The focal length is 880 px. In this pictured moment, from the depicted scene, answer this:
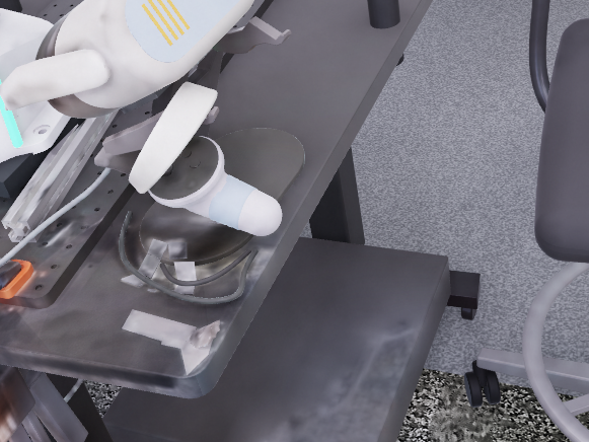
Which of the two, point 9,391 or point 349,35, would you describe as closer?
point 9,391

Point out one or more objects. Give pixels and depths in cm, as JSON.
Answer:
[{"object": "silver aluminium profiles", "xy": [82, 142], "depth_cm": 83.7}, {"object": "hand controller", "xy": [232, 202], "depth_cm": 67.5}]

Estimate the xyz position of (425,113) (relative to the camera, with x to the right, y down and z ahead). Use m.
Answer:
(0.342, -0.281, 2.323)

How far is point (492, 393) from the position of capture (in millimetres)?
1536

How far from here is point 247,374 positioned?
146.3 centimetres

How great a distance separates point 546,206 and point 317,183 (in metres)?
0.285

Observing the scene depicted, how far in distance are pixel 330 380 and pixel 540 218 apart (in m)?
0.595

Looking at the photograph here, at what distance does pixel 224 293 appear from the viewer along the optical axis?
68.7 centimetres

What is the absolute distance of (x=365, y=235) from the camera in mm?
1983

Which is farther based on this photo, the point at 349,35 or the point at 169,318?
the point at 349,35

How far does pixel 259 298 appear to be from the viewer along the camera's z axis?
0.700 meters

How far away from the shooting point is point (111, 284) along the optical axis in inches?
28.29

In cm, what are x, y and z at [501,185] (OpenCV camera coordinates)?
(47.9, -8.2, 204.9)

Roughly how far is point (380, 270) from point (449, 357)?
0.231 metres

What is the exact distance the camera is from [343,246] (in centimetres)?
167.3

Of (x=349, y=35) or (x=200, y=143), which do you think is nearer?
(x=200, y=143)

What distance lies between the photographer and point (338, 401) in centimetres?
138.6

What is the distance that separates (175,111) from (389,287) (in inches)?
38.85
